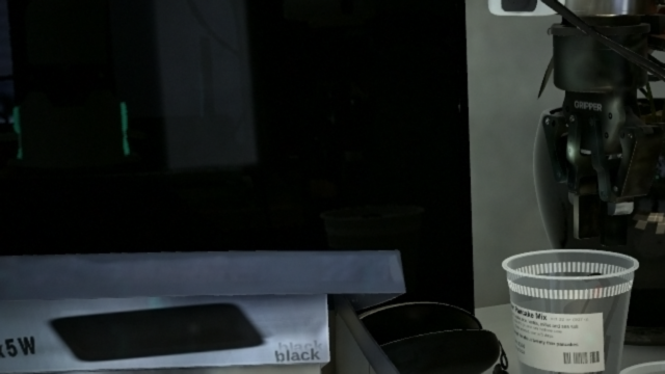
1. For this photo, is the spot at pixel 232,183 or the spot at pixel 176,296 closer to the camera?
spot at pixel 176,296
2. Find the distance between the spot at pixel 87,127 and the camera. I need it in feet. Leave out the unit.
4.1
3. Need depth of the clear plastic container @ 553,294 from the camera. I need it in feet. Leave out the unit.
3.9
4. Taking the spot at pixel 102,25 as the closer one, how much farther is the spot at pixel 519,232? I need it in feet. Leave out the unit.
1.6
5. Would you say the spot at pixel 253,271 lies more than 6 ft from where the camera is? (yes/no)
no
